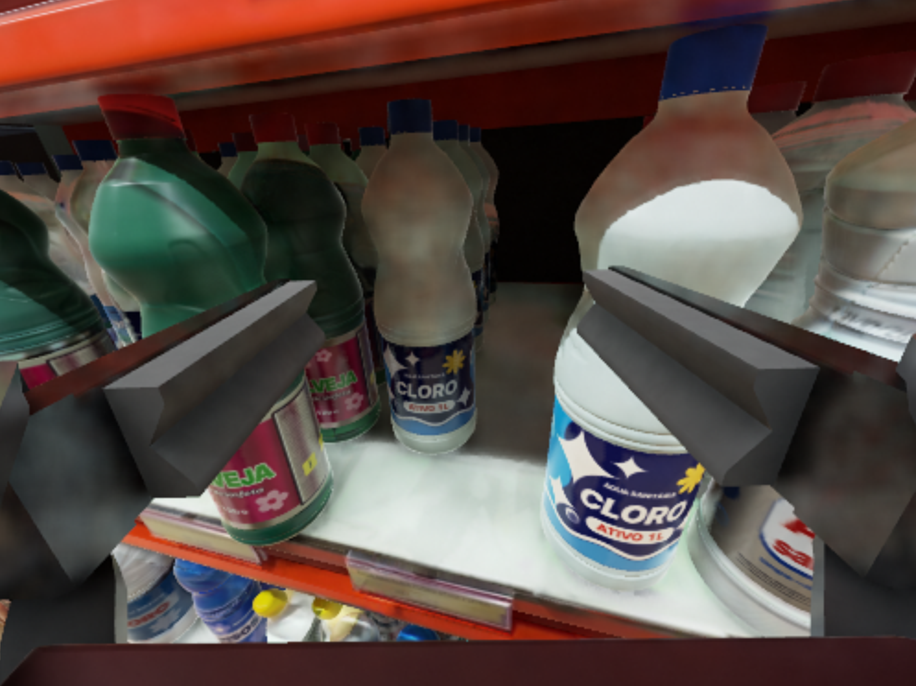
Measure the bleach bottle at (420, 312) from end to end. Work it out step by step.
True size ≈ 23.1 cm
Opposite edges: (414, 133), (426, 453)
Size in pixels = sqrt((426 - 414)^2 + (453 - 133)^2) = 320 px
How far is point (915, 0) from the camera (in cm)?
32.9
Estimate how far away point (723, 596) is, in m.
0.190
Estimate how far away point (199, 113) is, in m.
0.651
